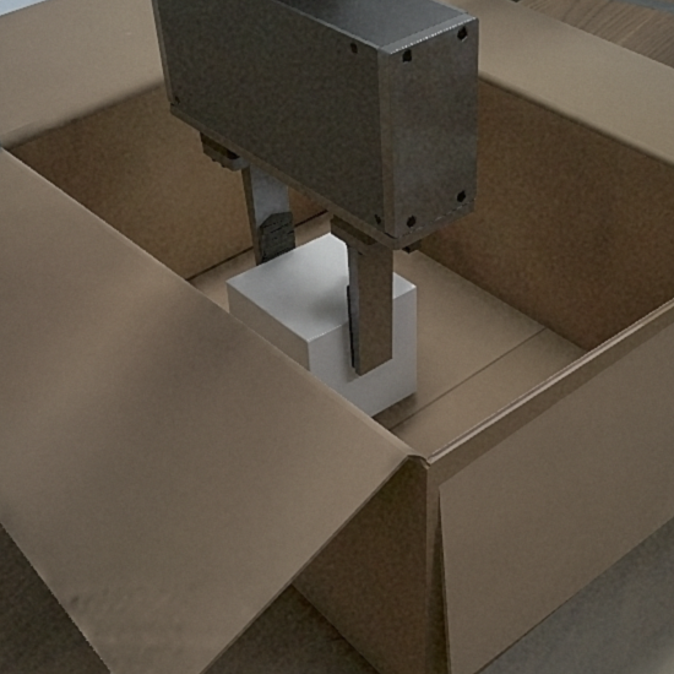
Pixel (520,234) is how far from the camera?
About 614 mm
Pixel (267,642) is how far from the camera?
About 487 mm
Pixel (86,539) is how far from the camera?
About 388 mm
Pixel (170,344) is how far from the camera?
About 437 mm
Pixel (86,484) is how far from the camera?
About 403 mm
